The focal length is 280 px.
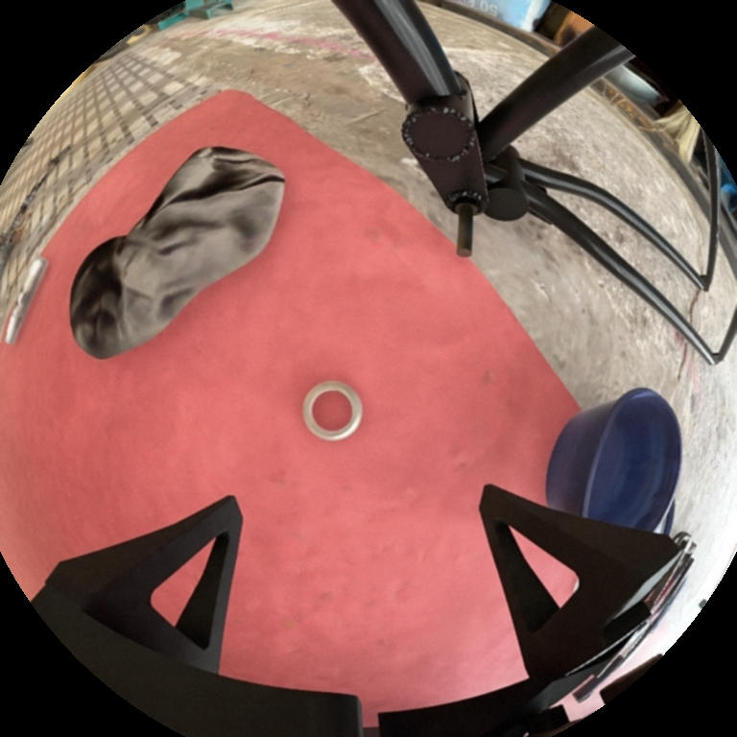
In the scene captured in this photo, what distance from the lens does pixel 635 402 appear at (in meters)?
0.153

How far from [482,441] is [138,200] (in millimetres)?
410

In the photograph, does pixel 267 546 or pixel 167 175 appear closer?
pixel 267 546

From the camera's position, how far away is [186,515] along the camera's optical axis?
0.552 ft

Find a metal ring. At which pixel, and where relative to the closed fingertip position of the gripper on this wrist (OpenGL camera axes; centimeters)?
(310,418), offset (-3.1, 2.5, -6.4)

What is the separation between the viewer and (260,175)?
186mm

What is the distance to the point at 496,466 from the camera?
0.601 ft

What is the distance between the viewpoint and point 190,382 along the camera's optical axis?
181 mm

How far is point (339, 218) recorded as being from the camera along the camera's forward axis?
0.660 ft

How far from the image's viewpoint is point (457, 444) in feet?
0.604

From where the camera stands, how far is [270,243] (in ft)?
0.644

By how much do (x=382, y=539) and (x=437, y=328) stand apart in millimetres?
154

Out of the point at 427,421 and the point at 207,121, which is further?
the point at 207,121

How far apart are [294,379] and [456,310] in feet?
0.406

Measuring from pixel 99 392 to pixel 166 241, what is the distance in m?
0.155

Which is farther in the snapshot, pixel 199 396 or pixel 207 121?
pixel 207 121

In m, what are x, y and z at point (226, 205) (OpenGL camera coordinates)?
(-0.106, 0.122, -0.170)

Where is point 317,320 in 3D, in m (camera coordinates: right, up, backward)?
(-0.035, 0.033, -0.190)
